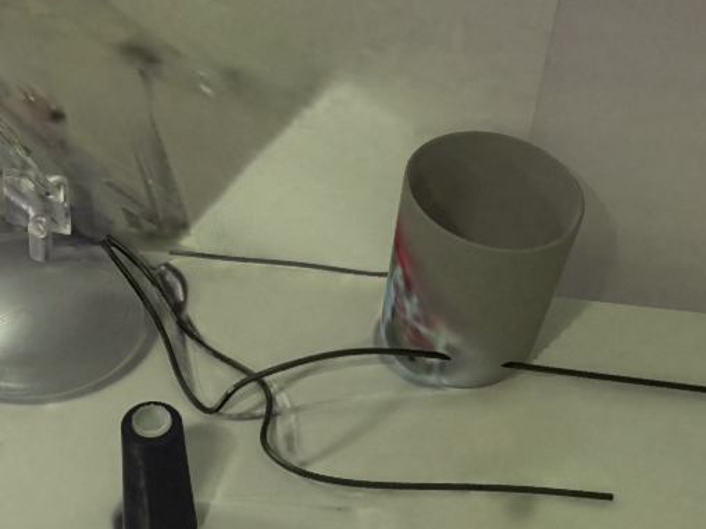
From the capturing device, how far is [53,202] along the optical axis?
65.94 inches

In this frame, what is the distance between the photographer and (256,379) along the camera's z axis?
5.332 ft

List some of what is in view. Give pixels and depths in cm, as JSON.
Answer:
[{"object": "black thread cone", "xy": [152, 458], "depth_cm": 146.2}, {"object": "grey cylindrical container", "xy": [489, 215], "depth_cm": 172.3}, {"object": "silver desk lamp", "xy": [40, 279], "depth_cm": 168.9}]

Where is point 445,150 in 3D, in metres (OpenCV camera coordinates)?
(0.075, -0.092, 1.671)

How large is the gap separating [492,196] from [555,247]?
136mm

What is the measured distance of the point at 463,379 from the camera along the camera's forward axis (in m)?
1.68

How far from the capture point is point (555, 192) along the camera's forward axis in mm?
1670

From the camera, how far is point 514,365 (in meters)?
1.68

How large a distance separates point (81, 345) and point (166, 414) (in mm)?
211

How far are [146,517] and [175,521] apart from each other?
0.02 metres

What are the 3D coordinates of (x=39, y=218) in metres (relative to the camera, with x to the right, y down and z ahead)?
(-0.254, -0.037, 1.675)

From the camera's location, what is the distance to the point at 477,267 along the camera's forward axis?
1.58 metres

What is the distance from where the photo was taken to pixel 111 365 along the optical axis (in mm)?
1665

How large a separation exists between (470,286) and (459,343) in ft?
0.22

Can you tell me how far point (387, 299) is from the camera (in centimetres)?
169.1
